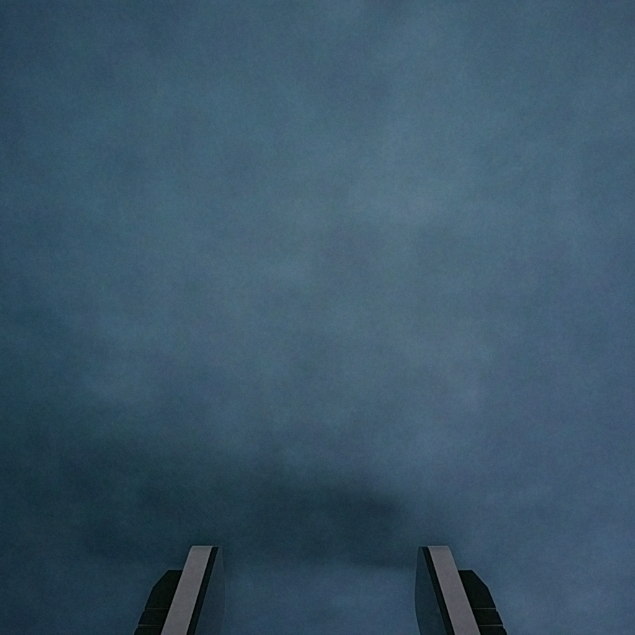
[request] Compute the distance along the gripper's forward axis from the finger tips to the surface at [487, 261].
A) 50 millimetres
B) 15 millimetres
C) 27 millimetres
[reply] B
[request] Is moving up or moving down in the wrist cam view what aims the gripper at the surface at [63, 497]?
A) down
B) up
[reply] B
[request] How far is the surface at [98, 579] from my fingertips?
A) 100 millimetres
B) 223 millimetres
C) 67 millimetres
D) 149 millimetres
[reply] C
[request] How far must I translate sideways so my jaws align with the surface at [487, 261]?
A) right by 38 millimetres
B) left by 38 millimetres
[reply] A
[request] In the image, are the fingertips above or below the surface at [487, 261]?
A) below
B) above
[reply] A
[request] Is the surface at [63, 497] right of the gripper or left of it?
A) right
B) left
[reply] B
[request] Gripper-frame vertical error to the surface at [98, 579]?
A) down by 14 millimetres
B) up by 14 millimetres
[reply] A
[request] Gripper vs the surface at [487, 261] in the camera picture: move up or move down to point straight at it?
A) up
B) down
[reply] A
